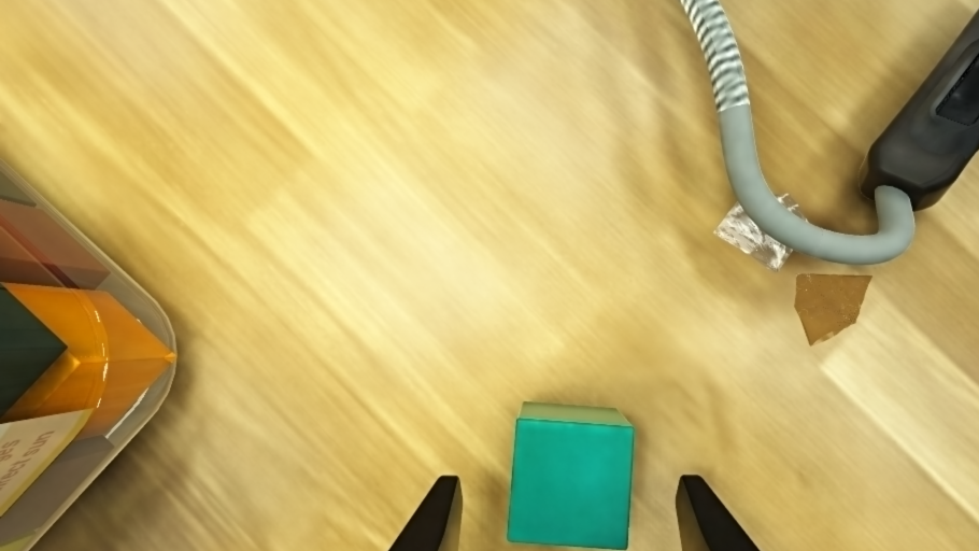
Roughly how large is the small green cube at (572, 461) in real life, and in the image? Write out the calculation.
Actual size ≈ 3.1 cm
Edges: (567, 545), (577, 405)
Size in pixels = √((577 - 567)² + (545 - 405)²) = 140 px
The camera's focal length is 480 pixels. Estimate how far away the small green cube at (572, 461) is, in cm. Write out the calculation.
Distance = focal length × actual size / size in pixels = 480 × 3.1 / 140 = 10.6 cm
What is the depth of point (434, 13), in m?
0.136
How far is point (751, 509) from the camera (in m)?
0.125
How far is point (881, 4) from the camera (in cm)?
13.8
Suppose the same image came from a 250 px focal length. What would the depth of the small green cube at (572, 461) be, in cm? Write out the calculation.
Distance = focal length × actual size / size in pixels = 250 × 3.1 / 140 = 5.5 cm
